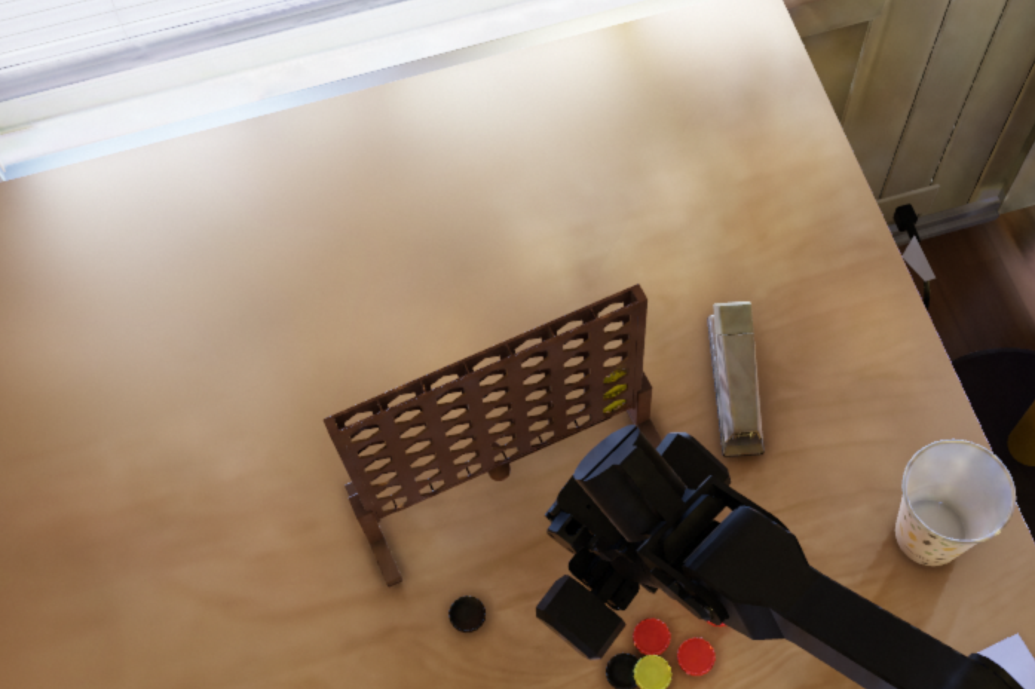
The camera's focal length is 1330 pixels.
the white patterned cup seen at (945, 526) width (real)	111 mm
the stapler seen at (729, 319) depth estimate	1196 mm
